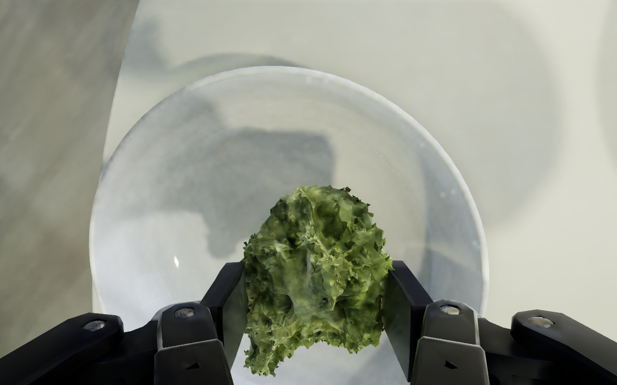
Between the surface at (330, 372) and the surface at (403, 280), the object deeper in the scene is the surface at (330, 372).
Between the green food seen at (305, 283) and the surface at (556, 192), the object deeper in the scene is the surface at (556, 192).
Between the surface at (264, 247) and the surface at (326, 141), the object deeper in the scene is the surface at (326, 141).
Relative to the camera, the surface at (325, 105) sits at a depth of 19cm.
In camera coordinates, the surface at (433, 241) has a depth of 20cm.
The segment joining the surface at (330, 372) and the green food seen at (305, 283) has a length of 12cm.
